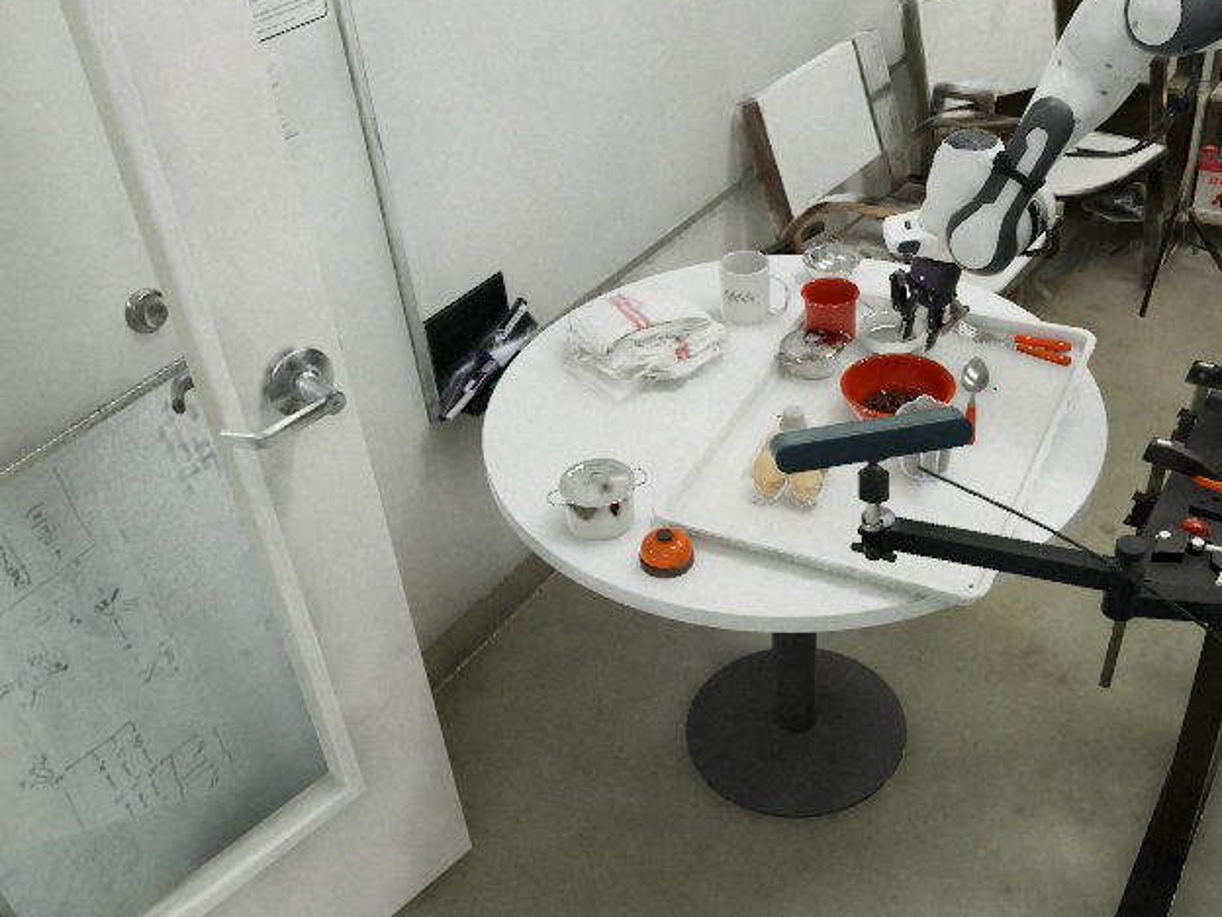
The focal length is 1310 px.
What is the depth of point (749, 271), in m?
2.14
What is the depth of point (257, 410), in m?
1.54
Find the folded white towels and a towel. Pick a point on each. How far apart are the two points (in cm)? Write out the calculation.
Folded white towels: at (600, 375), depth: about 201.1 cm
Towel: at (619, 320), depth: about 199.8 cm
Difference across the image: about 8.8 cm
Depth difference = 201.1 - 199.8 = 1.3 cm
Straight-line distance = sqrt(difference across the image^2 + depth difference^2) = sqrt(8.8^2 + 1.3^2) = 8.9 cm
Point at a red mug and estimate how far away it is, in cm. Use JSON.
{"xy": [823, 312], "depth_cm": 200.3}
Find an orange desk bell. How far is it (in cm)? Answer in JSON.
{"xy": [664, 541], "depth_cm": 164.5}
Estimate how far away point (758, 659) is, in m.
2.51
